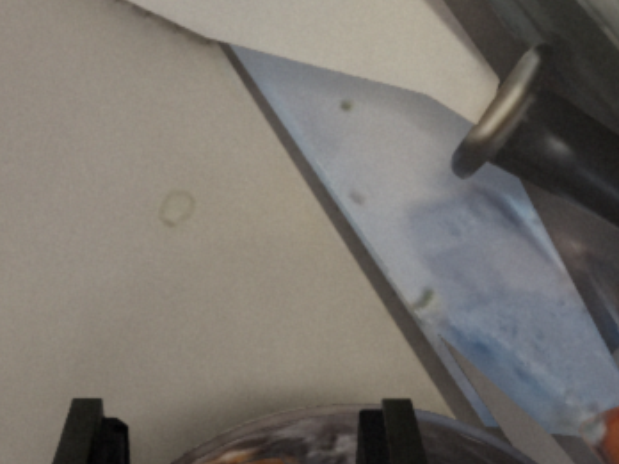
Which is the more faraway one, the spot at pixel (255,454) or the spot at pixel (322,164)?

The spot at pixel (322,164).

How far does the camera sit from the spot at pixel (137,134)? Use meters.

Roughly 0.32 meters.

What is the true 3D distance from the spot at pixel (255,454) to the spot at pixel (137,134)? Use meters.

Roughly 0.11 meters.

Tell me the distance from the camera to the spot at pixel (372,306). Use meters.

Roughly 0.34 meters.

